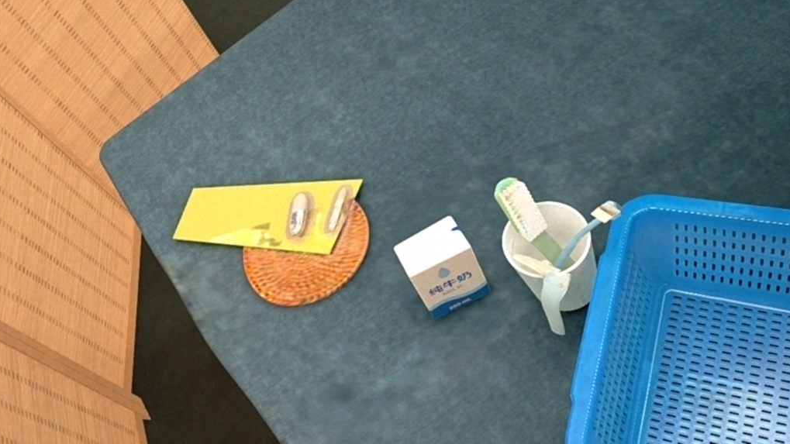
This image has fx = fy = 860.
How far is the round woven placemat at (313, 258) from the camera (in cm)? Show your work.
True span ≈ 15.0 cm
Edge pixels: (251, 285), (368, 236)
Span in pixels = sqrt((368 - 251)^2 + (285 - 236)^2) = 127 px
Depth = focal length * true span / span in pixels = 860 * 15.0 / 127 = 101.6 cm
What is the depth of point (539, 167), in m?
0.96
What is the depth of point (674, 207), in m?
0.77
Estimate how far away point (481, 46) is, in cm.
109.0
